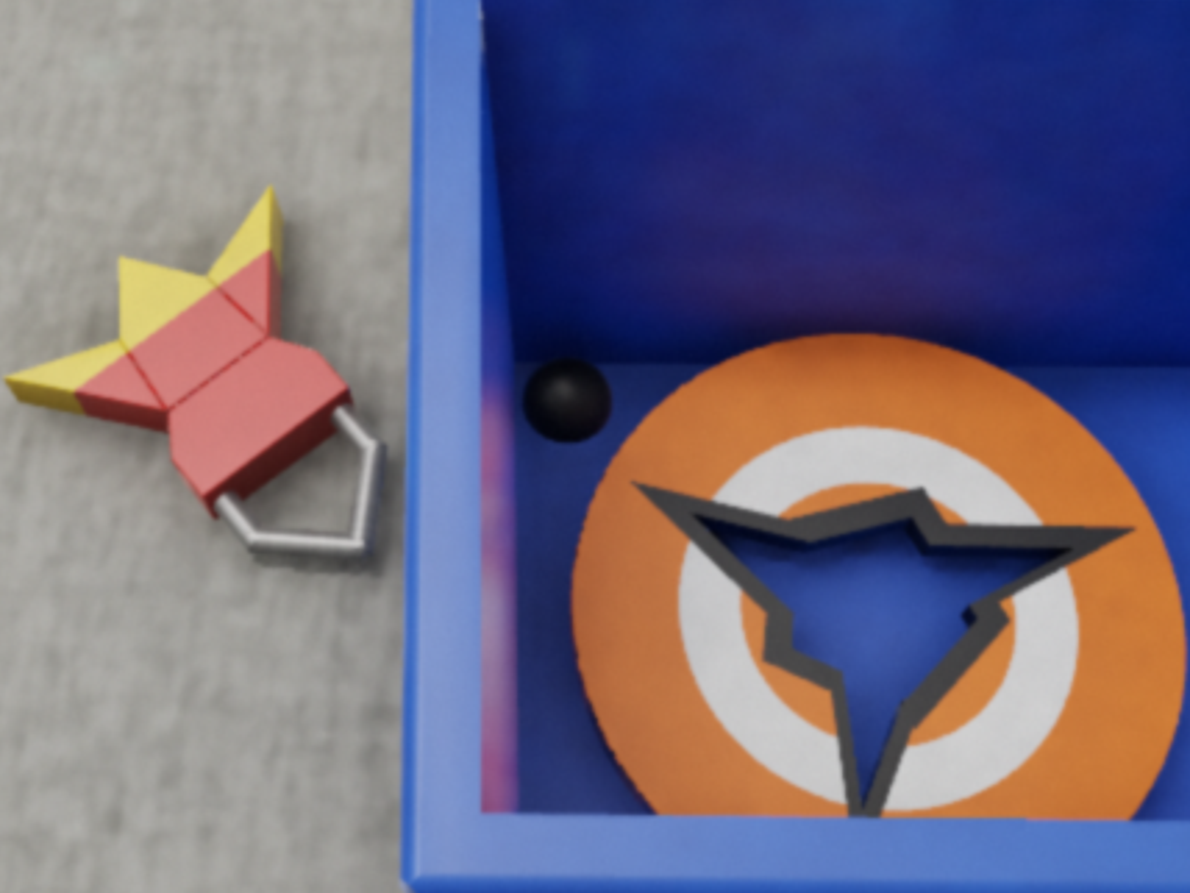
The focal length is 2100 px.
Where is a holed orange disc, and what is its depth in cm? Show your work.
Position in the image: (1110, 644)
Edge pixels: (572, 573), (1175, 579)
Apparent size = √((1175 - 572)² + (579 - 573)²) = 603 px
Actual size ≈ 6.1 cm
Depth = focal length × actual size / apparent size = 2100 × 6.1 / 603 = 21.2 cm
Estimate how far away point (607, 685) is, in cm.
21.0
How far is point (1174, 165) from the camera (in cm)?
20.0
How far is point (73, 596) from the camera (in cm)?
22.8
